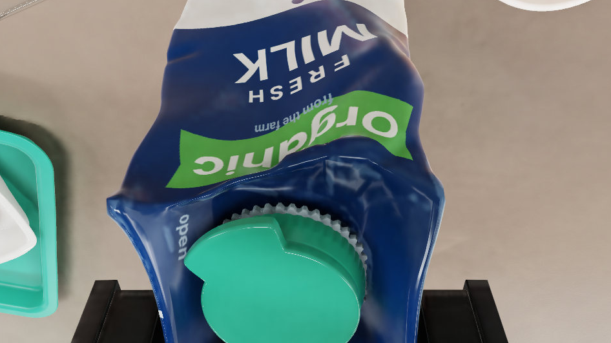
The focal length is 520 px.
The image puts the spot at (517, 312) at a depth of 0.609 m.
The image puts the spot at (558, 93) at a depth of 0.423 m.
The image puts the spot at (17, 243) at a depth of 0.509 m.
